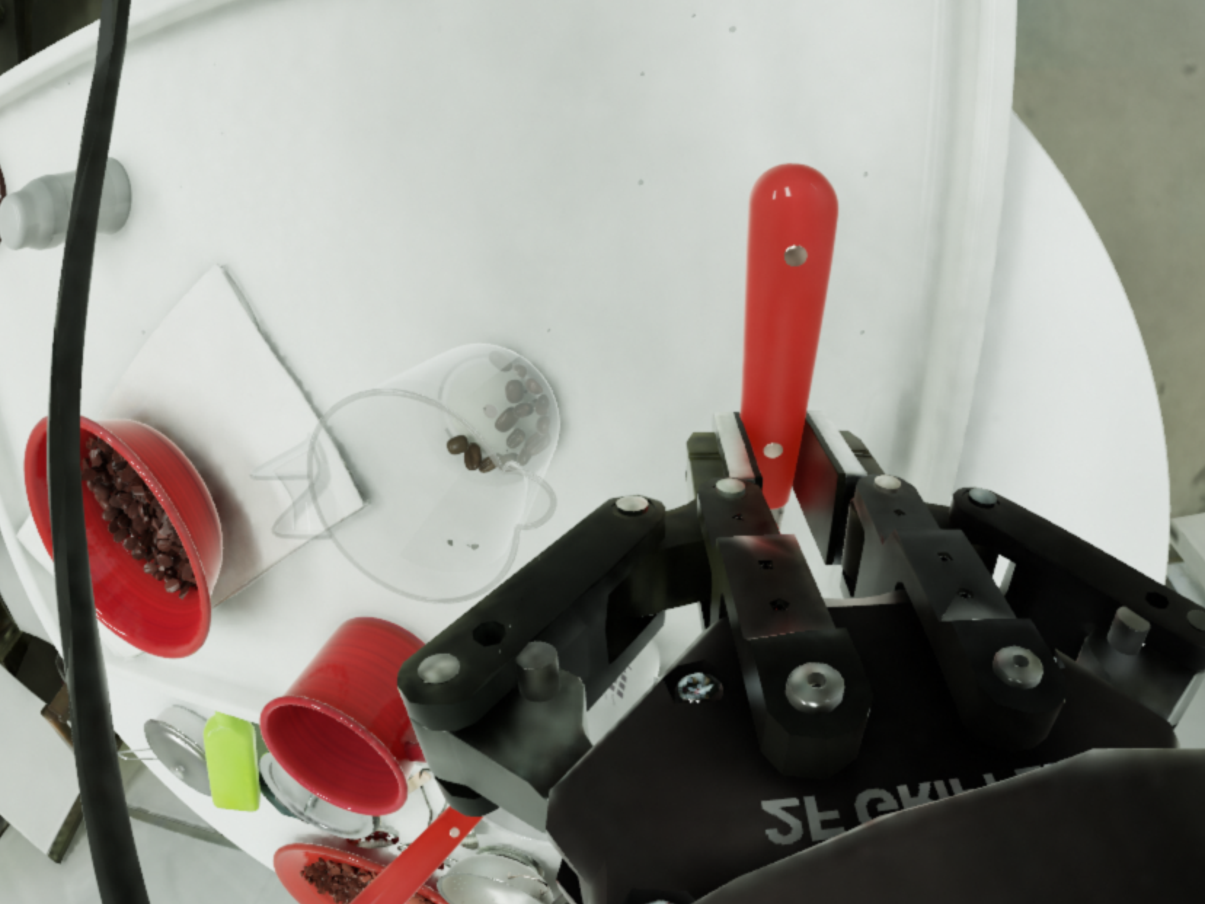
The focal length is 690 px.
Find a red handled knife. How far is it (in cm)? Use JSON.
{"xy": [774, 227], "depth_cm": 12.0}
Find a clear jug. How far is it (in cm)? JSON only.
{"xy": [412, 533], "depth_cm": 26.3}
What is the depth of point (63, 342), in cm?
6.9
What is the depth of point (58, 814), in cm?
99.1
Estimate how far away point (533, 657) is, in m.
0.09
